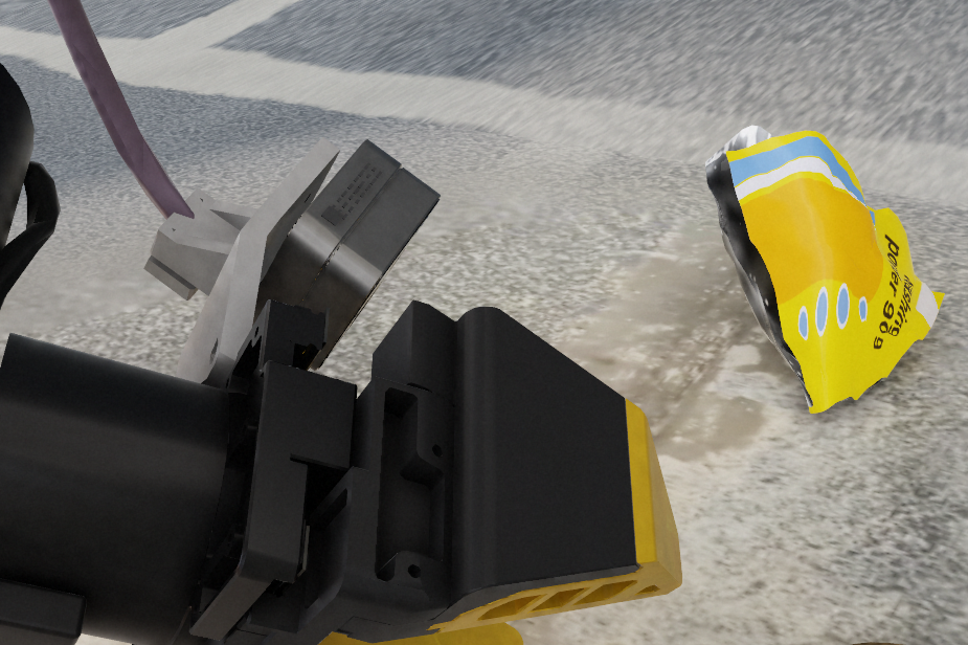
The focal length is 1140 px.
how wide the torn yellow packet at (824,297) is?
[A] 8.0 cm [B] 4.8 cm
Answer: A
How long does the torn yellow packet at (824,297) measure from end to end?
[A] 14.7 cm [B] 23.6 cm [C] 9.1 cm
Answer: A
Report the depth value at the torn yellow packet at (824,297).
[A] 277.3 cm [B] 53.4 cm [C] 160.1 cm [D] 92.5 cm
Answer: B
